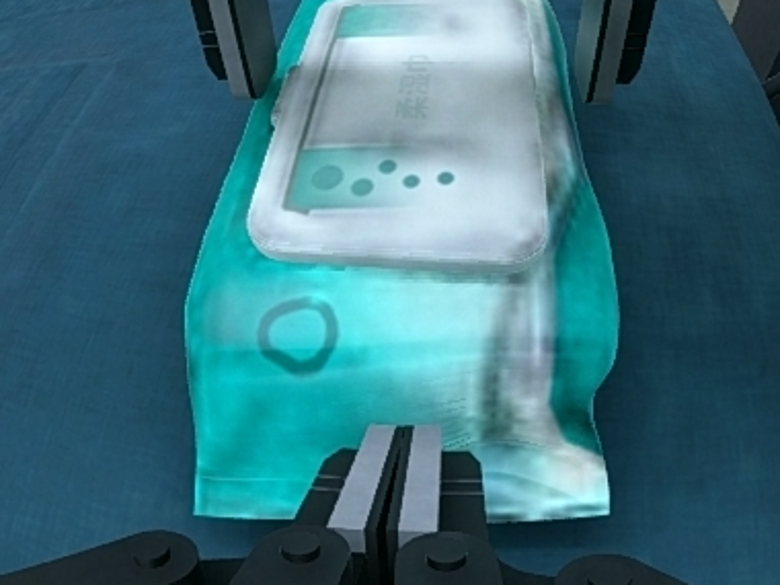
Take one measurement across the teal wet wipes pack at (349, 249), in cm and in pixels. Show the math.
Physical span ~ 9.2 cm
Edge pixels: (201, 247), (611, 254)
Span in pixels = sqrt((611 - 201)**2 + (254 - 247)**2) = 410 px
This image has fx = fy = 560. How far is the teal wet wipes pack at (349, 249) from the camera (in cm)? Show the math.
Distance from the camera = focal length * physical span / span in pixels = 560 * 9.2 / 410 = 12.6 cm
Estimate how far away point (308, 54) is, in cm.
15.1
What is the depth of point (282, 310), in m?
0.108
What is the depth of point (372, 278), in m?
0.113
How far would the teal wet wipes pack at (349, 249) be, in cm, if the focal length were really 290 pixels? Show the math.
Distance from the camera = focal length * physical span / span in pixels = 290 * 9.2 / 410 = 6.5 cm
